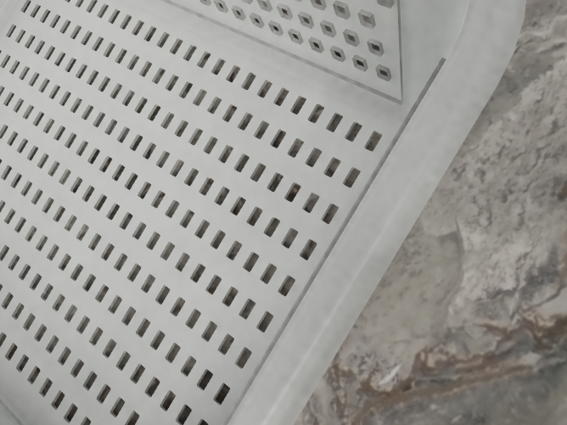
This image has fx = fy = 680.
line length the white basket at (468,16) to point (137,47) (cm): 22.1
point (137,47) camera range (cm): 33.0
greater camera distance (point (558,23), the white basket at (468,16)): point (558,23)
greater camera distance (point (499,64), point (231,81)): point (231,81)
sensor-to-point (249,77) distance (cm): 30.1
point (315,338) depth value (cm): 13.9
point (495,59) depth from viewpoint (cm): 14.0
